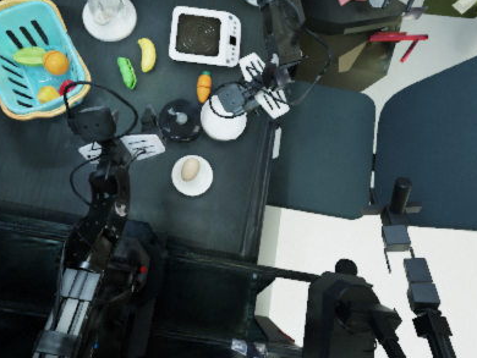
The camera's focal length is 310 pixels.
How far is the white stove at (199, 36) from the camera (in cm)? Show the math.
True span ≈ 18.1 cm
Endpoints: (171, 33), (239, 41)
Apparent span = √((239 - 171)² + (41 - 33)²) = 68 px
Depth = focal length × true span / apparent span = 310 × 18.1 / 68 = 82.5 cm
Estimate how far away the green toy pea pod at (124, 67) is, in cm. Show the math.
True span ≈ 8.0 cm
Endpoints: (121, 57), (130, 87)
Apparent span = √((130 - 121)² + (87 - 57)²) = 31 px
Depth = focal length × true span / apparent span = 310 × 8.0 / 31 = 80.0 cm
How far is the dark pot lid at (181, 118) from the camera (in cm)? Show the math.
True span ≈ 11.8 cm
Endpoints: (181, 98), (181, 144)
Apparent span = 144 - 98 = 46 px
Depth = focal length × true span / apparent span = 310 × 11.8 / 46 = 79.5 cm
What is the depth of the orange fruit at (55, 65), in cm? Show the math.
True span ≈ 5.8 cm
Endpoints: (49, 73), (65, 56)
Apparent span = √((65 - 49)² + (73 - 56)²) = 23 px
Depth = focal length × true span / apparent span = 310 × 5.8 / 23 = 78.2 cm
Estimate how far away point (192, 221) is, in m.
0.753
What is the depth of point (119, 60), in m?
0.781
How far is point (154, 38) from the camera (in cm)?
82.7
